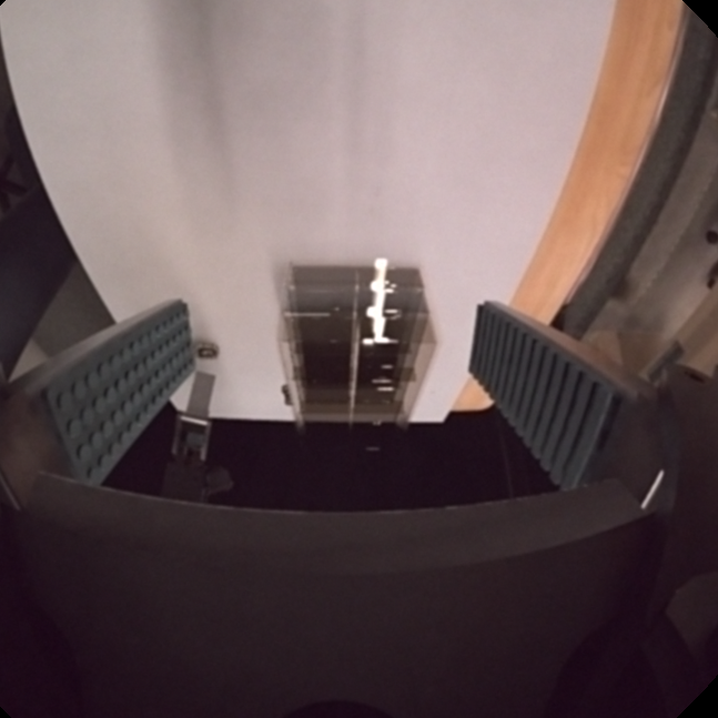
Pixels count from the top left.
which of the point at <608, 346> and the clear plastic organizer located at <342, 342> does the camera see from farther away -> That's the point at <608, 346>.
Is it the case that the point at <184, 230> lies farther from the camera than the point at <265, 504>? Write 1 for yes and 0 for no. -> 0
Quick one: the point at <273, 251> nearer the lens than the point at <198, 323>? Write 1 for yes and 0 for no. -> 1
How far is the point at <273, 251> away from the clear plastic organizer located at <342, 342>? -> Somewhere around 122 mm.
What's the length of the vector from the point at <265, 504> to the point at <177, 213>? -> It comes to 1292 mm.
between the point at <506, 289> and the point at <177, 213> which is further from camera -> Farther: the point at <506, 289>
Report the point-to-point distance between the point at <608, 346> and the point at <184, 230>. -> About 1687 mm, straight-line.
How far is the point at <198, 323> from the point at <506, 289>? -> My estimate is 365 mm.
